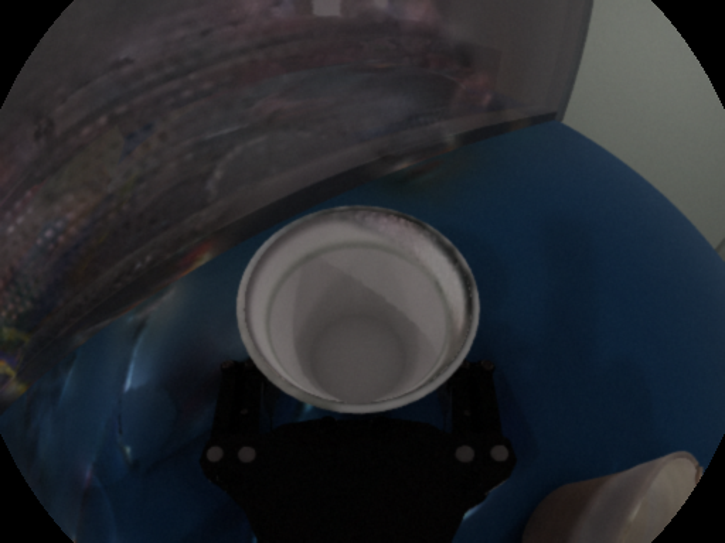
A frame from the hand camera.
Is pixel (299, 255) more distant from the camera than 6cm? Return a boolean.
true

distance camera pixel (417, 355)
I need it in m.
It's about 0.120m away.

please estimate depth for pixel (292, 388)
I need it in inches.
2.5in.

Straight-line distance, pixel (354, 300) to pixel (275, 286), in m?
That's roughly 0.051m.

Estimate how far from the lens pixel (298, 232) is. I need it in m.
It's 0.105m away.

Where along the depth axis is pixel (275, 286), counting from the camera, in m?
Depth: 0.104m.

